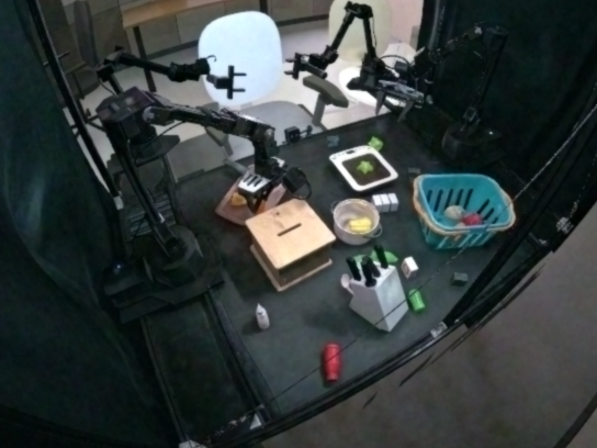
**How far into the scene is the white toy stove at 347,166, counting from the camera? Report lengths in meters.**
0.995 m.

**What depth would a depth sensor at the camera report for the blue basket at 480,182? Report lengths in meters.**
0.858 m.

**How broad is the round container at 360,212? Report lengths in meters.**
0.120 m.

**Distance of the wooden box at 289,224 from the lens? Report lengths in meters.**
0.761 m.

